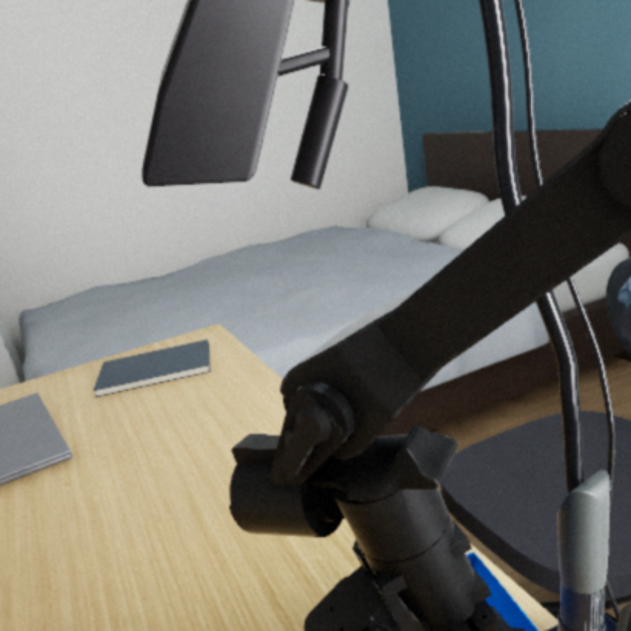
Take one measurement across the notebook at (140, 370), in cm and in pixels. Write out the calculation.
Real size ≈ 21.0 cm
Opposite edges: (97, 380), (209, 355)
Apparent size = √((209 − 97)² + (380 − 355)²) = 115 px
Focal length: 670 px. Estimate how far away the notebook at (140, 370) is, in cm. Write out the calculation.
Depth = focal length × real size ÷ apparent size = 670 × 21.0 ÷ 115 = 122.3 cm
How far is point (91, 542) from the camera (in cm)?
78.7
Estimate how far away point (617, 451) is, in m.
1.317
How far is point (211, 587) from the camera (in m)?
0.678
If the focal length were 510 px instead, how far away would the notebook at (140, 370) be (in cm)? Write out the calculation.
Depth = focal length × real size ÷ apparent size = 510 × 21.0 ÷ 115 = 93.1 cm
